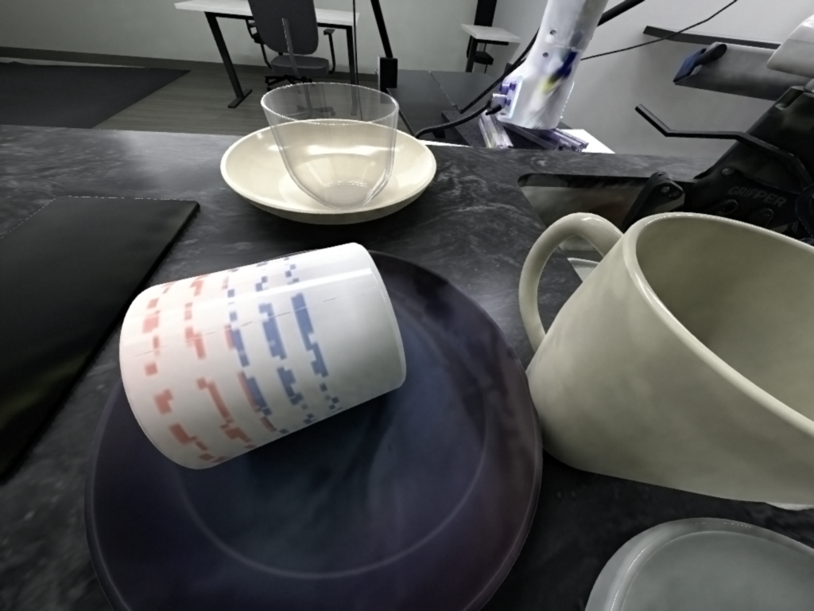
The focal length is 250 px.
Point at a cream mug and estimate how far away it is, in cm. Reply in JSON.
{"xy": [618, 370], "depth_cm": 7.9}
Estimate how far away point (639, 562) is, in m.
0.08
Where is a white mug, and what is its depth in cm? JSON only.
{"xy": [323, 319], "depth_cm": 9.3}
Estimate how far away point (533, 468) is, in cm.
11.6
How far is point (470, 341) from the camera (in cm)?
17.4
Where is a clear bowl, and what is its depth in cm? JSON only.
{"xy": [357, 132], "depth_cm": 18.4}
